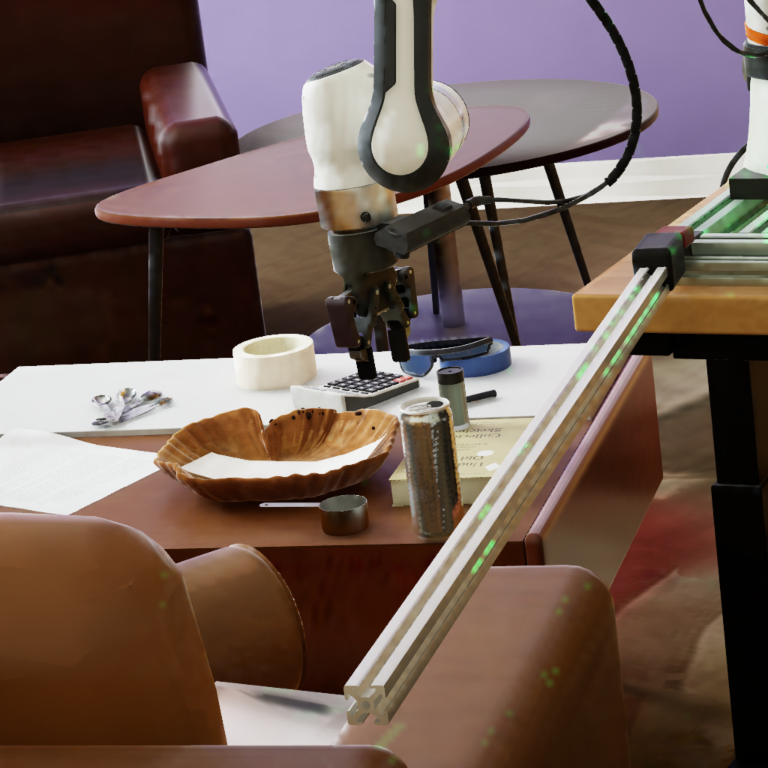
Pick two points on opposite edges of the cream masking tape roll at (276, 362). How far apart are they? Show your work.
True size ≈ 10.5 cm
Opposite edges: (234, 368), (314, 356)
Apparent size = √((314 - 234)² + (368 - 356)²) = 81 px
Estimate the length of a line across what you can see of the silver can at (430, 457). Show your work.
True size ≈ 15.7 cm
Opposite edges: (423, 397), (440, 541)
Apparent size = √((440 - 423)² + (541 - 397)²) = 145 px
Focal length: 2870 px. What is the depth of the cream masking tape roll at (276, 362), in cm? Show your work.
Depth = focal length · true size / apparent size = 2870 · 10.5 / 81 = 372.0 cm
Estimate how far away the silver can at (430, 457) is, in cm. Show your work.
Depth = focal length · true size / apparent size = 2870 · 15.7 / 145 = 310.8 cm
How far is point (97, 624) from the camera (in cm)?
196.0
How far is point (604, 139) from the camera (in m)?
4.98
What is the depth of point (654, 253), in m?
2.83
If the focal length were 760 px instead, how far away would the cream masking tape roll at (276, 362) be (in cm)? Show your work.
Depth = focal length · true size / apparent size = 760 · 10.5 / 81 = 98.5 cm
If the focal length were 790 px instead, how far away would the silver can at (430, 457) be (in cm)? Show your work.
Depth = focal length · true size / apparent size = 790 · 15.7 / 145 = 85.5 cm
